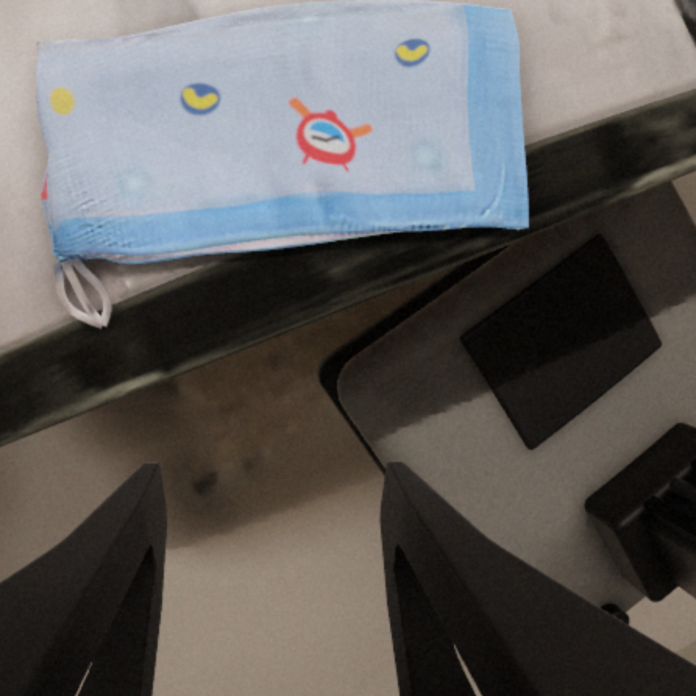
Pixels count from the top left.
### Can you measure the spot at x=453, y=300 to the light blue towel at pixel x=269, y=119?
Around 406 mm

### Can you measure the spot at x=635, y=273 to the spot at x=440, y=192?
Around 453 mm

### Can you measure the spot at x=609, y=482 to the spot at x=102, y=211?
Around 618 mm

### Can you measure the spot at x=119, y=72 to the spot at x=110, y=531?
Around 287 mm

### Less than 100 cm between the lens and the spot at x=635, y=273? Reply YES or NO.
YES

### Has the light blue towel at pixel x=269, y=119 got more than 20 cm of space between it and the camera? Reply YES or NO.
YES

